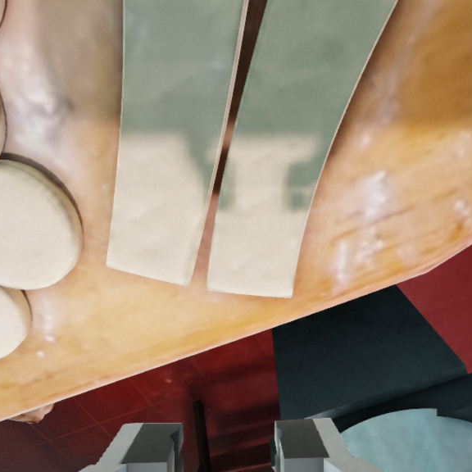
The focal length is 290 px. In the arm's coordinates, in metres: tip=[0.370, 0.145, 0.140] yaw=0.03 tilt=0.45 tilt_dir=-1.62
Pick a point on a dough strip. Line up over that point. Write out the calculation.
Dough strip: at (297, 117)
Spot straight below the gripper: (239, 274)
Offset right in the image ≈ 0.026 m
Offset up in the image ≈ 0.081 m
Image right, in the arm's axes = (cos(yaw), sin(yaw)) = (cos(0.03), sin(0.03)) = (1.000, 0.030)
Image up, in the arm's axes = (-sin(yaw), cos(yaw)) = (-0.030, 1.000)
Move = offset right × image right + offset up × image up = 0.026 × (1.000, 0.030) + 0.081 × (-0.030, 1.000) = (0.024, 0.082) m
New position = tip + move = (0.370, 0.145) + (0.024, 0.082) = (0.394, 0.227) m
Length of the move = √(0.024² + 0.082²) = 0.085 m
Lined up before moving (within 0.02 m)? 0.085 ≥ 0.02, so no
